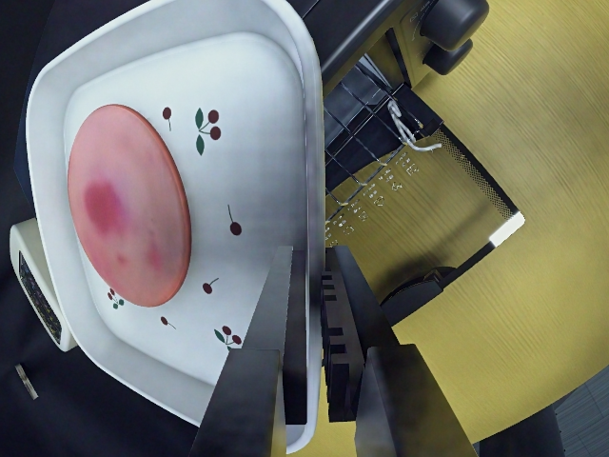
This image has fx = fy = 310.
> Is the pink ham slice seen at (131, 216) less than 0.2 m out from the lens? Write 1 for yes and 0 for no.
1
> Which of these two is further from the camera: the surface at (353, 400), the surface at (500, 285)? Reply in plain English.
The surface at (500, 285) is further away.
> What's the camera's distance to the surface at (447, 81)? Use meters. No need to be exact. Reply in plain English.
The camera is 0.24 m from the surface at (447, 81).
> Find the depth of the surface at (477, 416). Use meters. No need to be exact. Reply in plain English.
Close to 0.31 m.
> From the surface at (477, 416), how far is the pink ham slice seen at (131, 216)? Use meters. No need to be exact. Reply in plain English.
Around 0.43 m.
